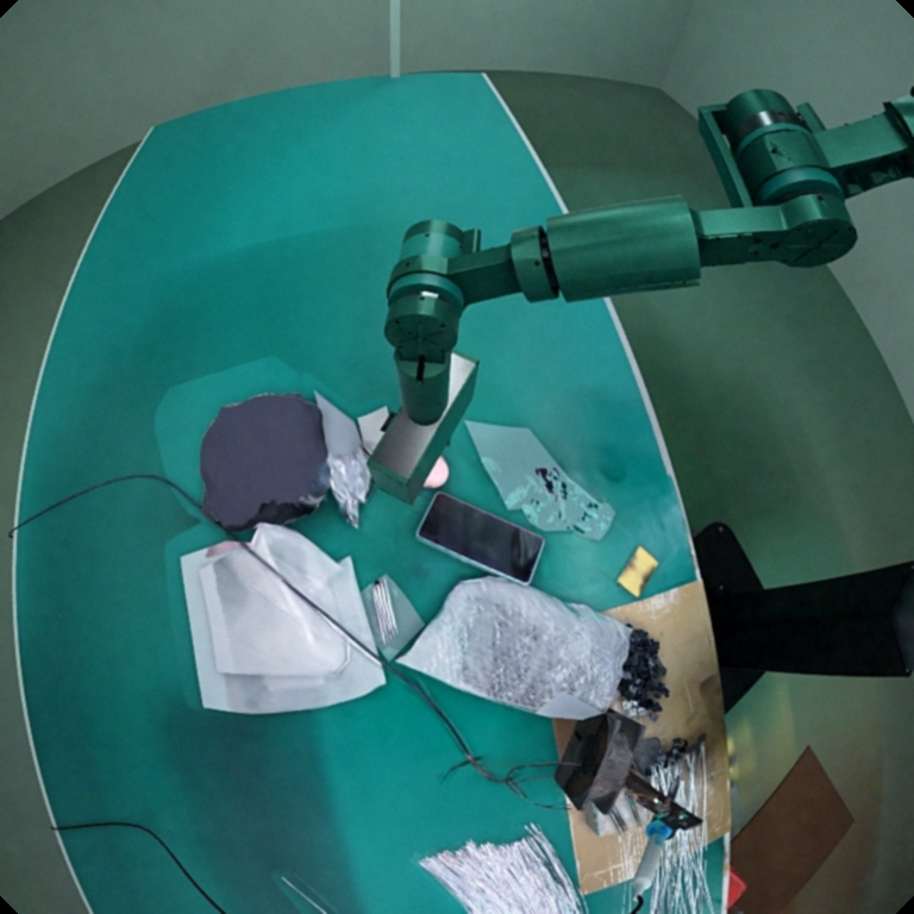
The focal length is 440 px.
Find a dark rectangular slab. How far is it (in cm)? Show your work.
Position in the image: (459, 533)
Edges: (424, 514), (536, 563)
Span in the image = sqrt((536 - 424)**2 + (563 - 514)**2) = 122 px
Physical span ~ 16.2 cm
Distance = focal length * physical span / span in the image = 440 * 16.2 / 122 = 58.4 cm
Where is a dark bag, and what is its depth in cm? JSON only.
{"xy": [256, 446], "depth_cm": 55.8}
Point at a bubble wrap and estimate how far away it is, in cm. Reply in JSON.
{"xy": [494, 627], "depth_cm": 51.5}
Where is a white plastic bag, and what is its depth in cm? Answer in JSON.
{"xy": [246, 631], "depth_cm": 49.6}
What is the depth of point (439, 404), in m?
0.373
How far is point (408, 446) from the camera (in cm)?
40.4
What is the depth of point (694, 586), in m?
0.577
